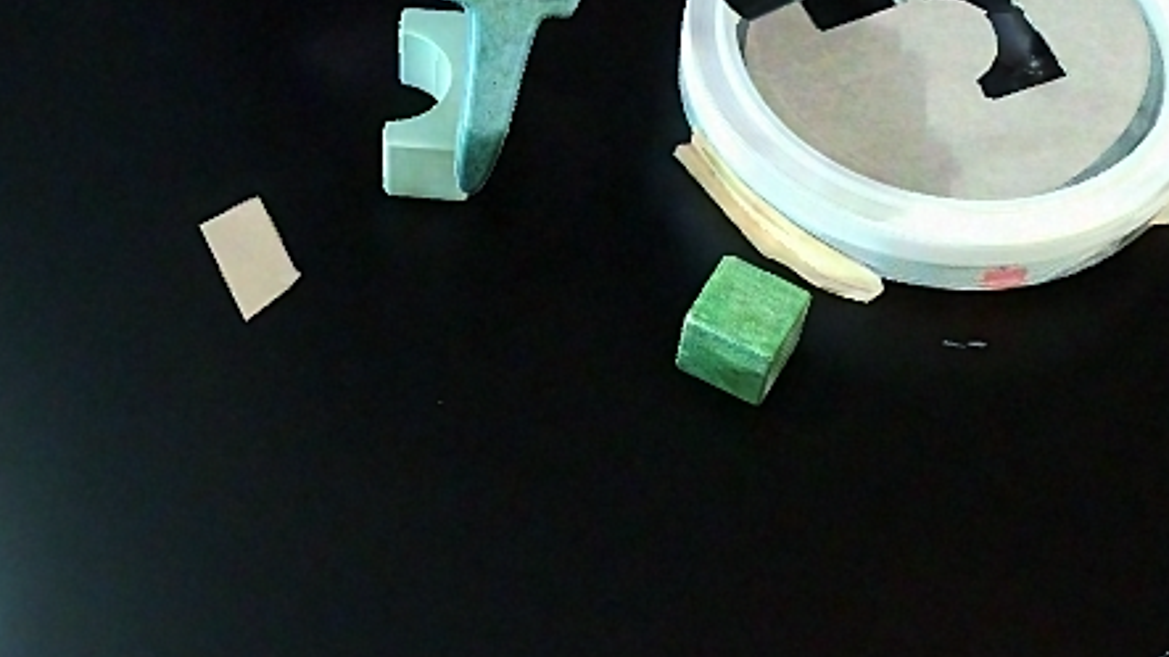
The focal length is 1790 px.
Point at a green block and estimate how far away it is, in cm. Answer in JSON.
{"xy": [734, 346], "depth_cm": 54.1}
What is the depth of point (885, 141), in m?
0.587
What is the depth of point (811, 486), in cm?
54.4
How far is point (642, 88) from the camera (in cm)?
63.4
